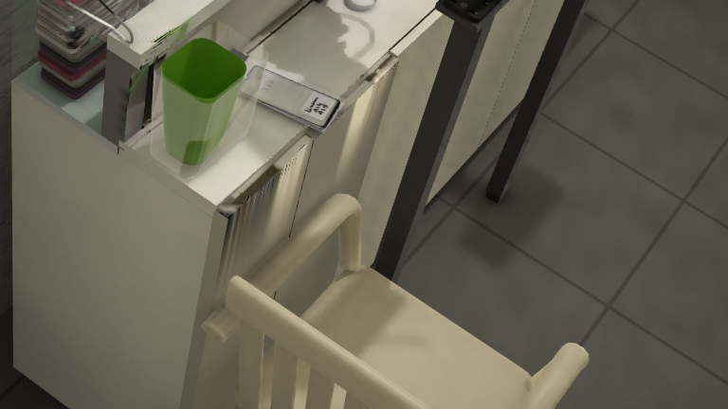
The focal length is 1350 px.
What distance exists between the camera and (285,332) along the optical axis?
200.8cm

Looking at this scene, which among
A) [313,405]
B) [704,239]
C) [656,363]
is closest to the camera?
[313,405]

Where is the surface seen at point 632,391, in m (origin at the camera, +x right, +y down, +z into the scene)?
(0.620, 0.432, 3.120)

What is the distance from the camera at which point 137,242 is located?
2264 millimetres

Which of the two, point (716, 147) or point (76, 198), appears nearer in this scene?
point (76, 198)

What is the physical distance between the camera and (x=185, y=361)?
241.1cm

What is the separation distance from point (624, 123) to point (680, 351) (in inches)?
28.96

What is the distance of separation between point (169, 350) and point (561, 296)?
3.850 feet

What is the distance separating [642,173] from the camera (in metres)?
3.573

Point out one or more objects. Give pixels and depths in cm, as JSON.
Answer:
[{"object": "pack", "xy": [284, 87], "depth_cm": 225.2}, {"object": "green plastic container", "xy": [209, 73], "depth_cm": 208.0}, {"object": "chair", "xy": [353, 326], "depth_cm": 255.2}]

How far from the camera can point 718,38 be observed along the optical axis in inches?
157.11

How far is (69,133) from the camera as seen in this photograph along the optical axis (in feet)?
7.161

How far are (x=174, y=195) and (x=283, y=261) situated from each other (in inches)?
11.46

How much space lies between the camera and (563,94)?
3.708 metres

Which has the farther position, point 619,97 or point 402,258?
point 619,97

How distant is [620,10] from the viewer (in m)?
3.982

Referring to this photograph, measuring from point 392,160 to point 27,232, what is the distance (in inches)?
29.65

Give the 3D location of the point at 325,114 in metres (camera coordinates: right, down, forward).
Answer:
(-0.063, -0.149, 2.228)
